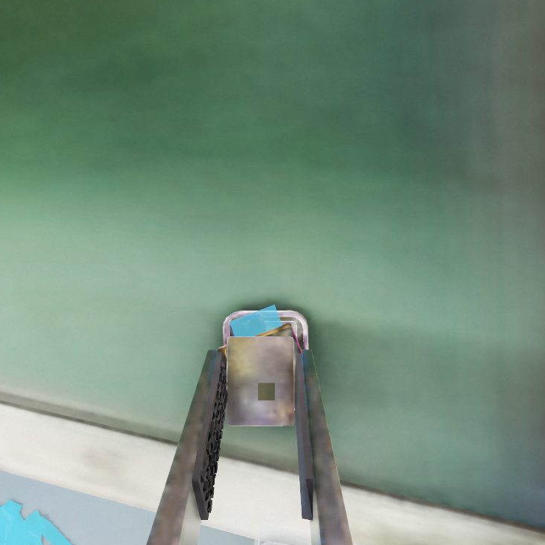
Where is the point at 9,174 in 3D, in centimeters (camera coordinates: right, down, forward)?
(-13.9, -5.2, 17.3)

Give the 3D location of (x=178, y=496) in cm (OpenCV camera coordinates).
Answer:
(-2.5, 5.9, 8.5)

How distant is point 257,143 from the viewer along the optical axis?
150 mm

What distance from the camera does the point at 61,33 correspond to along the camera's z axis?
0.16 m

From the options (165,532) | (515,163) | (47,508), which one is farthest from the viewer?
(47,508)

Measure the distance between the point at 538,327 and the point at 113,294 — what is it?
0.20m

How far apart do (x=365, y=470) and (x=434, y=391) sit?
51 mm

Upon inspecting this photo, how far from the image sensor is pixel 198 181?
156 mm

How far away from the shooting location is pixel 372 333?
0.15m

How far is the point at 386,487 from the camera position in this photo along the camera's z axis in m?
0.15

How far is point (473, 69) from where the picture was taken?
0.13m

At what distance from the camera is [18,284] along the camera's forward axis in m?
0.18

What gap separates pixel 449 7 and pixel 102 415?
0.825ft

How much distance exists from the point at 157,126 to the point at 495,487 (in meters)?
0.23

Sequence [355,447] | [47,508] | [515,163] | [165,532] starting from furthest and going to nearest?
1. [47,508]
2. [355,447]
3. [515,163]
4. [165,532]

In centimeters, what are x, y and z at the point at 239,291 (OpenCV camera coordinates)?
(-1.6, 0.9, 15.8)

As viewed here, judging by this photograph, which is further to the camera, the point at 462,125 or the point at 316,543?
the point at 462,125

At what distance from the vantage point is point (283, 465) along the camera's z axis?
0.16 meters

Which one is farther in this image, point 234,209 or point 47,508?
point 47,508

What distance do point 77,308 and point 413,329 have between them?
0.17 m

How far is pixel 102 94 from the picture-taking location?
16.1 centimetres

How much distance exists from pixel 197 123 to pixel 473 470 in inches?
8.06

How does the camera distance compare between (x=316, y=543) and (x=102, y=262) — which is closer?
(x=316, y=543)
